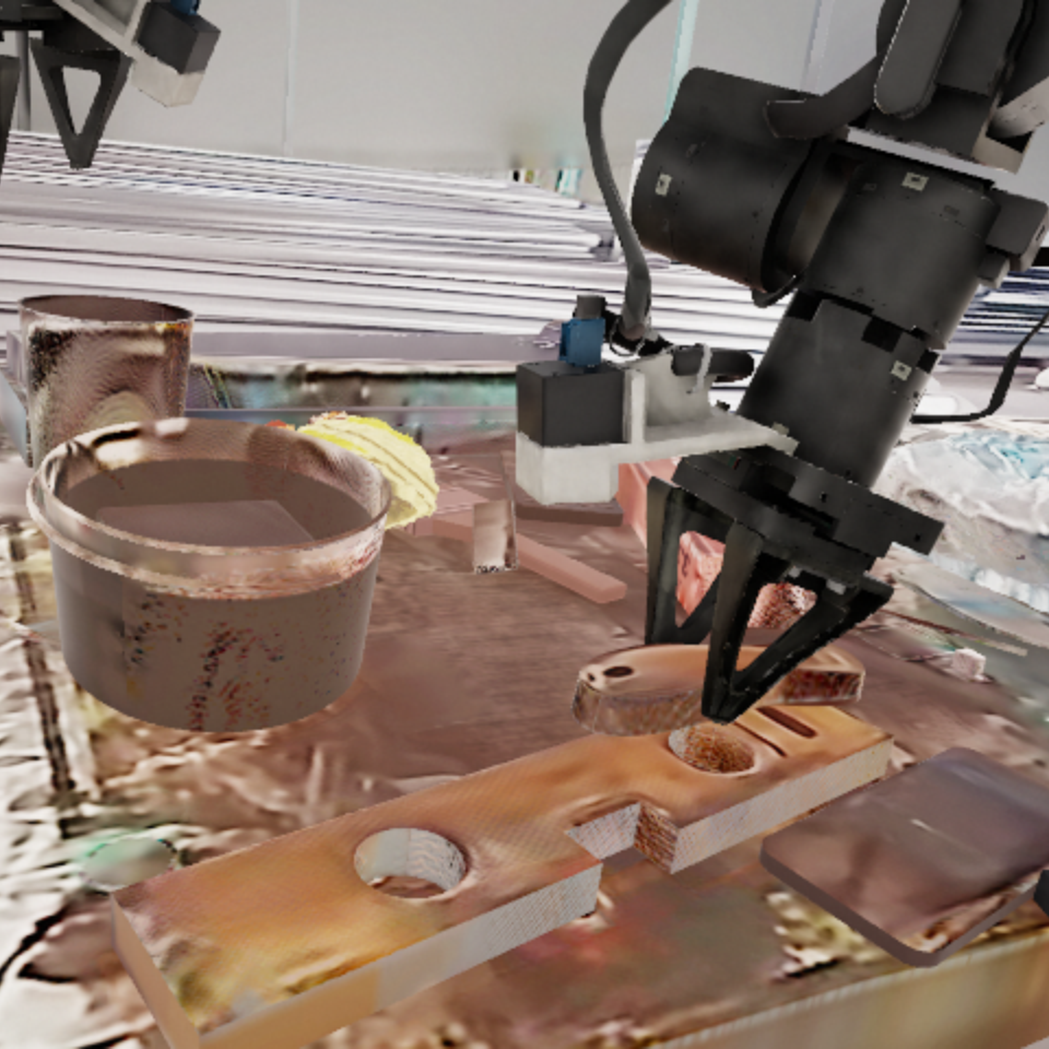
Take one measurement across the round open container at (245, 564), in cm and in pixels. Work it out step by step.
True span ≈ 13.2 cm
Edge pixels: (50, 544), (371, 605)
Apparent span = √((371 − 50)² + (605 − 544)²) = 327 px
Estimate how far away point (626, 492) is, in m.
0.745
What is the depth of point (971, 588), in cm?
65.9
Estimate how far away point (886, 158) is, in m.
0.363
